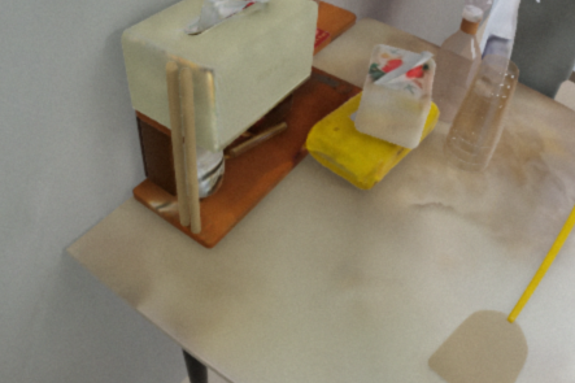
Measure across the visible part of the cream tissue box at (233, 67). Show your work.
Physical span ≈ 15.8 cm
Edges: (180, 1), (269, 110)
Span in pixels = √((269 - 180)² + (110 - 1)²) = 141 px
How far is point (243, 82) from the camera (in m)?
0.491
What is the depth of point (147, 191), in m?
0.649
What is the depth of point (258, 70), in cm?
50.5
